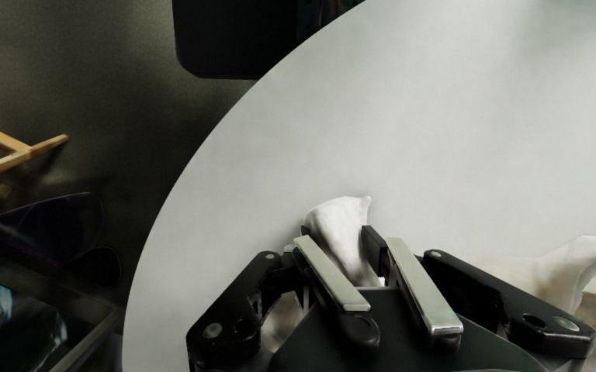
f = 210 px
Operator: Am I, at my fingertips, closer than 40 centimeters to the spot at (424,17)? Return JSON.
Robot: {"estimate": true}
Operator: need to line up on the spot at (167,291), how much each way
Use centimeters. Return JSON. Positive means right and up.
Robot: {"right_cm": -15.6, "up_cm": -6.8}
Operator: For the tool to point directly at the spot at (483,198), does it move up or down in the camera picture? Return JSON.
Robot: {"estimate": "up"}
